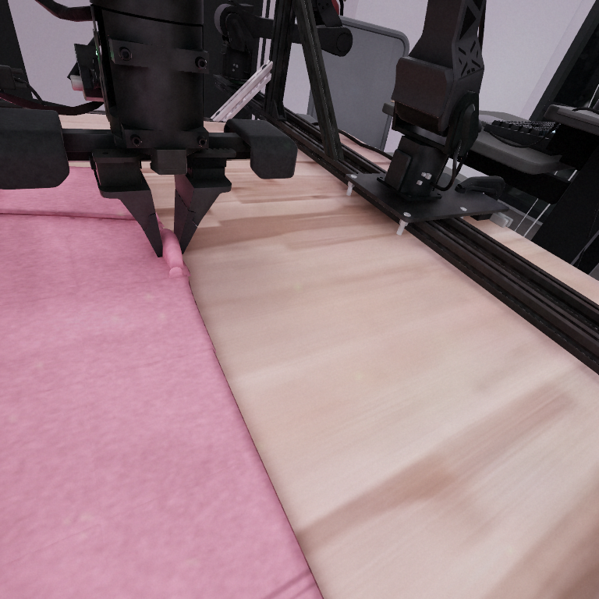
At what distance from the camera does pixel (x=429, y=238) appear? About 405 mm
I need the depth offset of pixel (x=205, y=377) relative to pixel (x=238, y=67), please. About -583 mm
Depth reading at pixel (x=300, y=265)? About 321 mm
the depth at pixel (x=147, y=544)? About 138 mm
